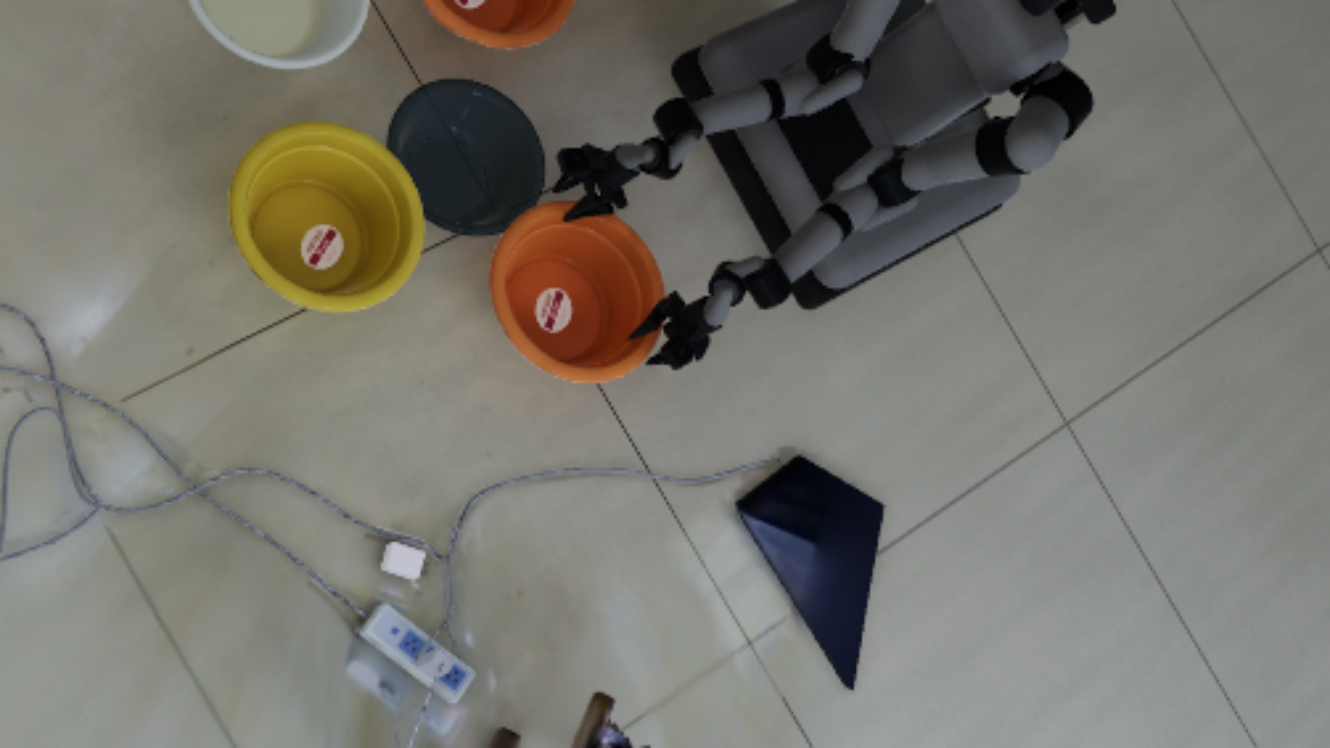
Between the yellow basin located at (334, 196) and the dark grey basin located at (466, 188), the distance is 22 cm.
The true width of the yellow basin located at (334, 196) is 30 cm.
